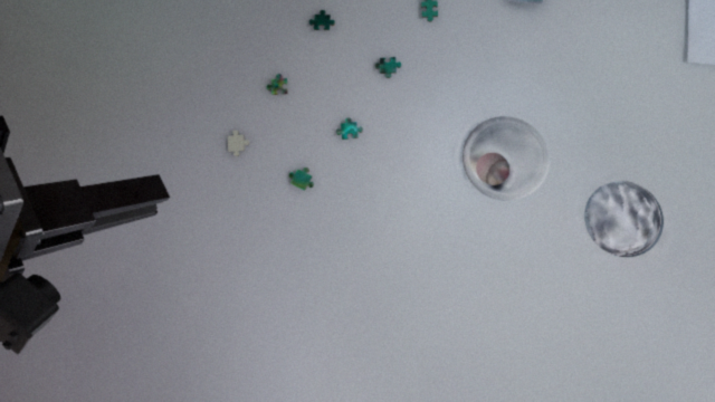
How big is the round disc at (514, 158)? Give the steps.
Actual span: about 6.7 cm
Edge pixels: (462, 158), (549, 158)
Span in the image = 549 - 462 = 87 px
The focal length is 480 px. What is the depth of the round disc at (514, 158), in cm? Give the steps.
Distance from the camera = focal length * actual span / span in the image = 480 * 6.7 / 87 = 37.0 cm
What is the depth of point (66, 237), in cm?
24.4
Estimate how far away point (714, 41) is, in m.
0.380
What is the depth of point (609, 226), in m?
0.367
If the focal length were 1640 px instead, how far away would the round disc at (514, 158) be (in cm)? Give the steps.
Distance from the camera = focal length * actual span / span in the image = 1640 * 6.7 / 87 = 126.3 cm
